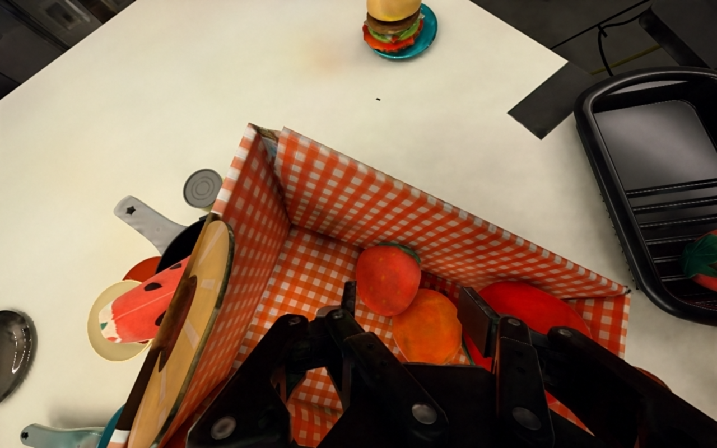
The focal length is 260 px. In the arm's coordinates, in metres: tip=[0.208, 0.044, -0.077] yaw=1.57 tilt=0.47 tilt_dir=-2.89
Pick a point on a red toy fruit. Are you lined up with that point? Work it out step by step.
Red toy fruit: pixel (396, 287)
Spot straight below the gripper: (405, 293)
Error right in the picture: about -0.006 m
Error up in the picture: about 0.004 m
Picture right, in the arm's axes = (cos(yaw), sin(yaw)) = (cos(1.57), sin(1.57)) = (0.001, 1.000)
Picture up, in the arm's axes = (-sin(yaw), cos(yaw)) = (-1.000, 0.001)
Move = error right * picture right + error up * picture up = -0.006 * (0.001, 1.000) + 0.004 * (-1.000, 0.001) = (-0.004, -0.006) m
Target = tip + move = (0.208, 0.044) + (-0.004, -0.006) = (0.204, 0.038) m
Distance to move = sqrt((-0.004)^2 + (-0.006)^2) = 0.007 m
Lined up (within 0.02 m)? 0.007 < 0.02, so yes
